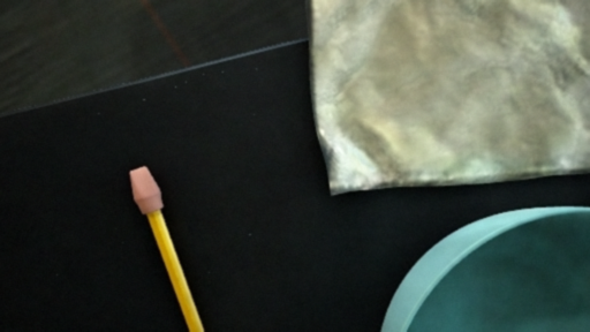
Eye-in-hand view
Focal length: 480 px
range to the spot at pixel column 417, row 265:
23.7 centimetres
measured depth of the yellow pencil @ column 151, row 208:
24.5 centimetres
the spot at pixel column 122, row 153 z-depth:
25.3 centimetres
